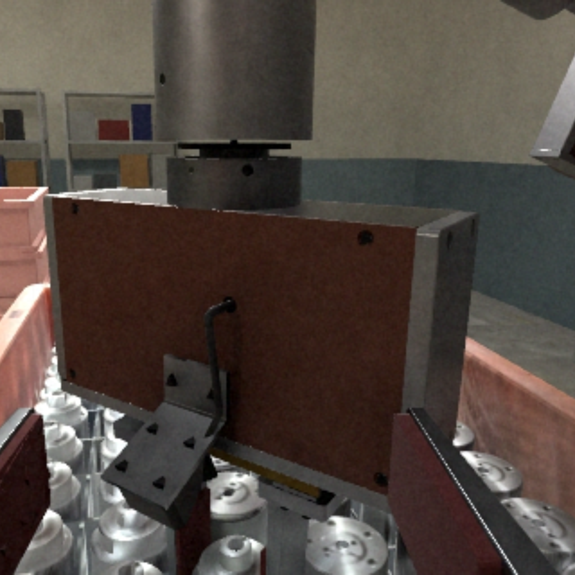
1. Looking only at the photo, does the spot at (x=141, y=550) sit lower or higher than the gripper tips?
lower
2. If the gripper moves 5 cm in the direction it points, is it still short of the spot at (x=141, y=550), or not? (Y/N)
Y
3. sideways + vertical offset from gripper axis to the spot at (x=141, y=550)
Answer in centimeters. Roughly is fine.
left by 4 cm, down by 12 cm
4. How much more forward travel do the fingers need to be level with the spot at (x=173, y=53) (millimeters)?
70 mm
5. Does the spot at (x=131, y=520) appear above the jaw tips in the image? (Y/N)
N
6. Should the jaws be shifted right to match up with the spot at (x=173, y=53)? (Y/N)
N
